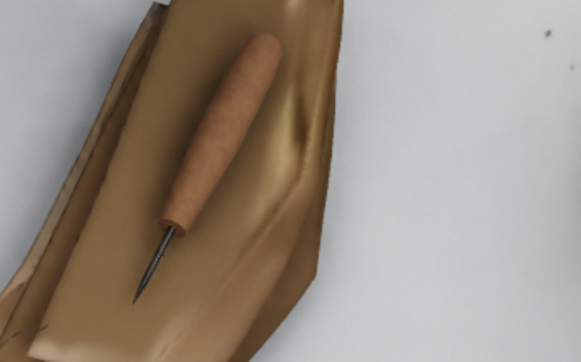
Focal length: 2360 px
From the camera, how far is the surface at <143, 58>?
73.1 centimeters

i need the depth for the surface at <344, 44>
76.8 centimeters

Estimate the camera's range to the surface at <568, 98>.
76.6 centimeters

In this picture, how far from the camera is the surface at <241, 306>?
67.7 centimeters

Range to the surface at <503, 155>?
75.3 centimeters

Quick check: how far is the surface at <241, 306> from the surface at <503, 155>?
12.0 centimeters

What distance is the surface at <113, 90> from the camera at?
73.2 centimeters

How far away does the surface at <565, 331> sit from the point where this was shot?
72.4 centimeters

